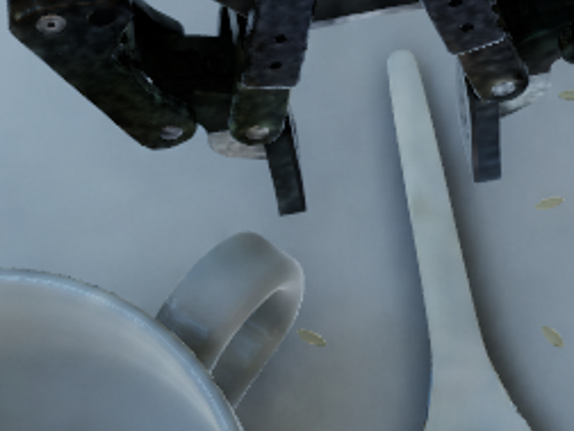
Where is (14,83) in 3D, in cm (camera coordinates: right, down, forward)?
(-7.7, -3.7, 48.6)

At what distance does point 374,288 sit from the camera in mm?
456

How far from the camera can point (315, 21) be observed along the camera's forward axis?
350 mm

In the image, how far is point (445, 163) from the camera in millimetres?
466

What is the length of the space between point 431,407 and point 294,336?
0.04 metres

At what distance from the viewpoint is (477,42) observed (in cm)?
35.2

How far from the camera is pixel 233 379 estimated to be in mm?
420

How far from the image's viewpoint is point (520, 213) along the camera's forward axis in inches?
18.07

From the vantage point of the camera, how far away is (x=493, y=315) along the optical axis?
1.478 feet

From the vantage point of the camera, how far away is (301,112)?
1.557 ft

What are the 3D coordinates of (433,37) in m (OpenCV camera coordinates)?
(0.040, -0.049, 0.478)

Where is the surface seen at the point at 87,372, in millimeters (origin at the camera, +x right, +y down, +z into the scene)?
(-49, 39, 427)

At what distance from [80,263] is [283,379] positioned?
65 mm

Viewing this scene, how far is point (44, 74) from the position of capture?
486 millimetres

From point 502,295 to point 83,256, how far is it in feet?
0.37
